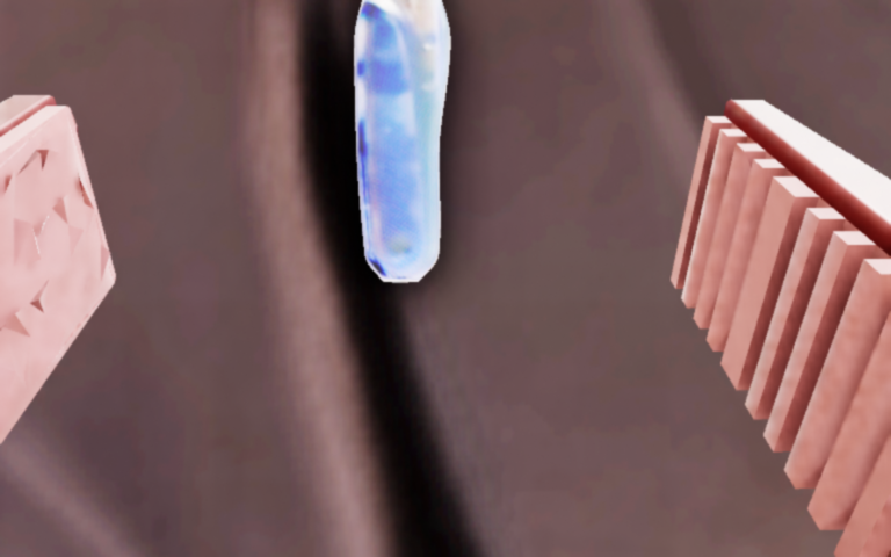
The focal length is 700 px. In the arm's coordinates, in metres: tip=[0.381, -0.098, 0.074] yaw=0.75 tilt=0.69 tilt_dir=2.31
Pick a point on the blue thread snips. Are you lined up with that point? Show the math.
Blue thread snips: pixel (408, 118)
Spot straight below the gripper: (406, 307)
Error right in the image ≈ 0.001 m
Error up in the image ≈ 0.050 m
Image right, in the arm's axes = (cos(yaw), sin(yaw)) = (cos(0.75), sin(0.75)) = (0.732, 0.682)
Image up, in the arm's axes = (-sin(yaw), cos(yaw)) = (-0.682, 0.732)
Move = error right × image right + error up × image up = 0.001 × (0.732, 0.682) + 0.050 × (-0.682, 0.732) = (-0.033, 0.037) m
New position = tip + move = (0.381, -0.098) + (-0.033, 0.037) = (0.348, -0.061) m
Length of the move = √((-0.033)² + 0.037²) = 0.050 m
Lined up (within 0.02 m)? 0.050 ≥ 0.02, so no
